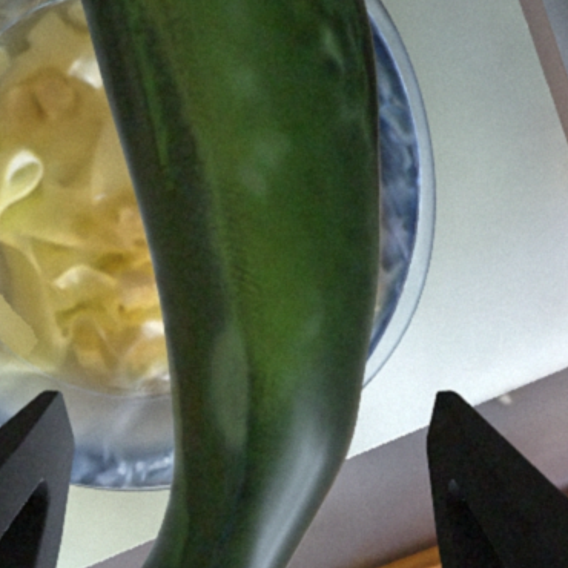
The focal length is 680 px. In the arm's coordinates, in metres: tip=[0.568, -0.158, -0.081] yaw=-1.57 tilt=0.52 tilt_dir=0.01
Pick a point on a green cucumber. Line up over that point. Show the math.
Green cucumber: pixel (234, 249)
Where the gripper would land: (252, 397)
Gap right in the image ≈ -0.003 m
Gap up in the image ≈ 0.029 m
Image right, in the arm's axes = (cos(yaw), sin(yaw)) = (cos(-1.57), sin(-1.57)) = (0.001, -1.000)
Image up, in the arm's axes = (-sin(yaw), cos(yaw)) = (1.000, 0.001)
Move = gap right × image right + gap up × image up = -0.003 × (0.001, -1.000) + 0.029 × (1.000, 0.001) = (0.029, 0.003) m
Target = tip + move = (0.568, -0.158) + (0.029, 0.003) = (0.597, -0.155) m
Length of the move = √(0.029² + 0.003²) = 0.029 m
Lined up already (within 0.02 m)? 0.029 ≥ 0.02, so no
